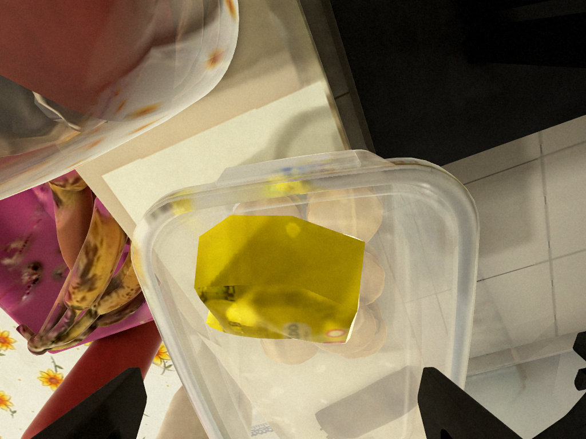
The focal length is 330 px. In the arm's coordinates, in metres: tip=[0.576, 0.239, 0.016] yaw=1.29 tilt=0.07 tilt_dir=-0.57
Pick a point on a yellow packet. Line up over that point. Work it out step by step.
Yellow packet: pixel (298, 255)
Spot straight below the gripper: (284, 334)
Offset right in the picture ≈ 0.005 m
Offset up in the picture ≈ 0.027 m
Picture right, in the arm's axes = (cos(yaw), sin(yaw)) = (cos(1.29), sin(1.29)) = (0.277, 0.961)
Picture up, in the arm's axes = (-sin(yaw), cos(yaw)) = (-0.961, 0.277)
Move = offset right × picture right + offset up × picture up = 0.005 × (0.277, 0.961) + 0.027 × (-0.961, 0.277) = (-0.025, 0.012) m
Goal = tip + move = (0.576, 0.239) + (-0.025, 0.012) = (0.551, 0.251) m
Distance to move = √((-0.025)² + 0.012²) = 0.028 m
Lined up before moving (within 0.02 m)? 0.028 ≥ 0.02, so no
